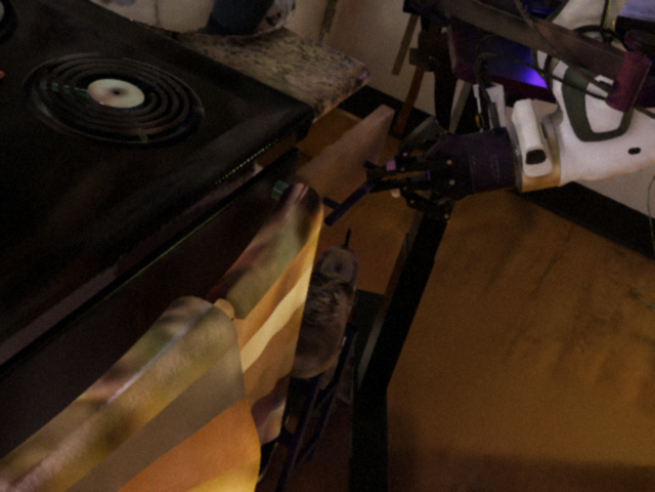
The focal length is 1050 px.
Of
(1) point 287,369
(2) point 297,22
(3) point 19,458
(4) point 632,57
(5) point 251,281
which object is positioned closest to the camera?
(3) point 19,458

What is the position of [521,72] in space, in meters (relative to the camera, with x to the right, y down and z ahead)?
(0.261, -0.234, 1.411)

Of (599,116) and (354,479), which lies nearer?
(599,116)

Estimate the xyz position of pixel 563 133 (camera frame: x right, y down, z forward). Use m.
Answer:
(0.278, -0.132, 1.234)

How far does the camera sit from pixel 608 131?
1206 millimetres

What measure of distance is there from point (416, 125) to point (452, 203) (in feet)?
5.79

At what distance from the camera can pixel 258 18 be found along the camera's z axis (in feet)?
4.29

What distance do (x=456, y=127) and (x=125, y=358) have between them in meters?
1.01

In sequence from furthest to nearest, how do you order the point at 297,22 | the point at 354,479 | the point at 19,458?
1. the point at 297,22
2. the point at 354,479
3. the point at 19,458

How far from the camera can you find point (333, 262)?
1.85 m

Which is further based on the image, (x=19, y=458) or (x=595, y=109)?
(x=595, y=109)

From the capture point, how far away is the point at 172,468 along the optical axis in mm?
846

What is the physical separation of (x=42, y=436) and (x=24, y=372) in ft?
0.21

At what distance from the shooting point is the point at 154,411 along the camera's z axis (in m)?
0.78

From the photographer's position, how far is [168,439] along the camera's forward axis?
82.4 centimetres

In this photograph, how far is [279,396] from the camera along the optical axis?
115.8cm

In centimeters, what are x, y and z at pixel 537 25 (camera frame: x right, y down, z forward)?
(21.1, -22.1, 105.1)

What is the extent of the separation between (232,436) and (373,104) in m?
2.26

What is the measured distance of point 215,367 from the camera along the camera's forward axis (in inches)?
33.50

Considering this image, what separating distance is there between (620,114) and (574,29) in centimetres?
11.9

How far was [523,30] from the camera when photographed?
41.74 inches

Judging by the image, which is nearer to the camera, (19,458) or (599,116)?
(19,458)

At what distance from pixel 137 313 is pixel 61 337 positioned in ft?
0.36
